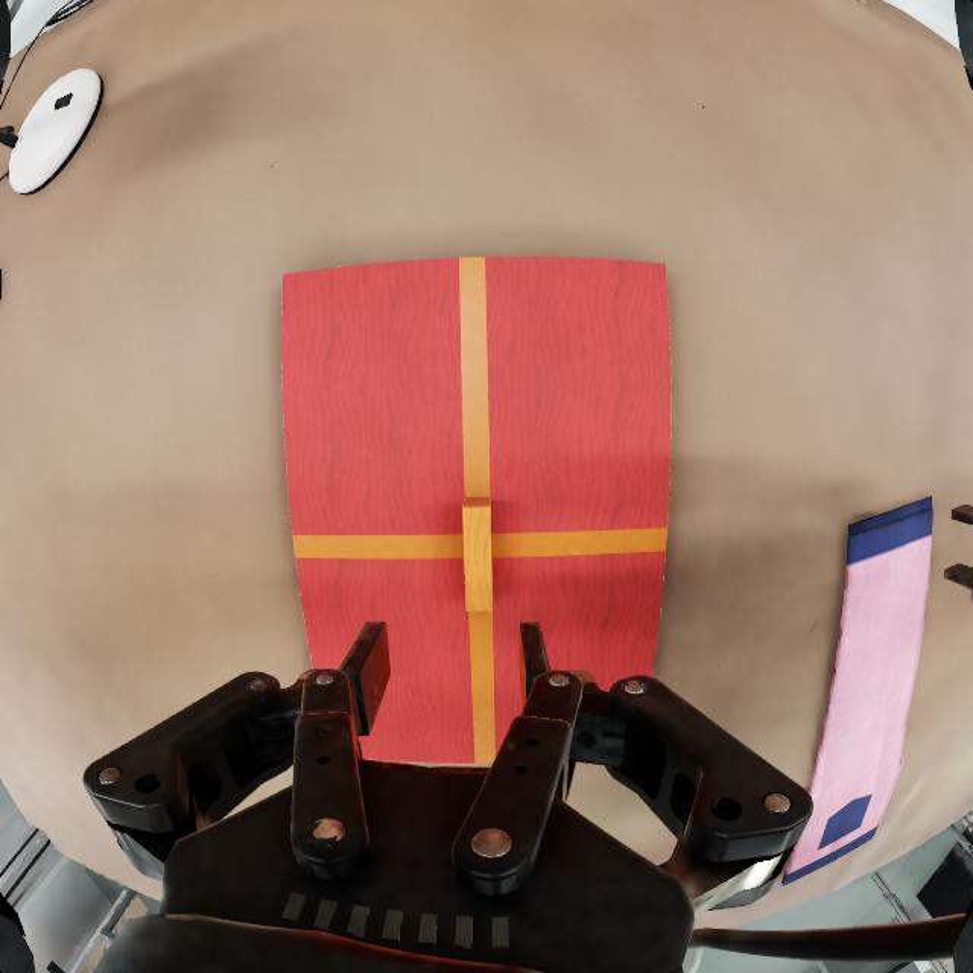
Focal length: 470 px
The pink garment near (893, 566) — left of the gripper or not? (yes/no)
no
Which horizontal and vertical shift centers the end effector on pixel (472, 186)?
right: 0.2 centimeters / up: 22.2 centimeters
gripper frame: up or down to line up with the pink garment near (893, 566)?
down
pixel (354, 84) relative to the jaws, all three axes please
left: 8.0 centimeters / up: 31.7 centimeters / forward: 12.4 centimeters
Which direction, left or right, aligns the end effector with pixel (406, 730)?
left
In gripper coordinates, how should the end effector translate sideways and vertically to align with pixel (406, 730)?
left: 4.3 centimeters / down: 12.6 centimeters
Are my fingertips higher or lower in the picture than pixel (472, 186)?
lower
